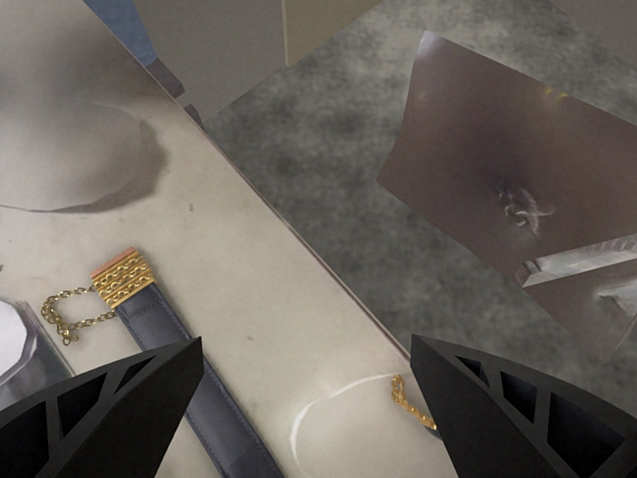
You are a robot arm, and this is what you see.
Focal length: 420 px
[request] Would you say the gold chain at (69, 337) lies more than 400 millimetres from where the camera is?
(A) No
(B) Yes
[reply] (A)
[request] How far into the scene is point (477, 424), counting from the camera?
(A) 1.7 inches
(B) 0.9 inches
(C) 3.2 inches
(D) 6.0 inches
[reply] (C)
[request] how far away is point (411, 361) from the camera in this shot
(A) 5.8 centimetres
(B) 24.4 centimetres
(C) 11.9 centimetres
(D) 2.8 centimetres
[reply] (C)
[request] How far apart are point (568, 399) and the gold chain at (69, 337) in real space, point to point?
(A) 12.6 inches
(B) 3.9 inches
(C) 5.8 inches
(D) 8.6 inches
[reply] (A)
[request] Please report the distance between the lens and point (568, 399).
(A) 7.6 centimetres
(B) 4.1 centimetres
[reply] (A)
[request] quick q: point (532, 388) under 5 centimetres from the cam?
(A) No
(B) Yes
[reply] (A)
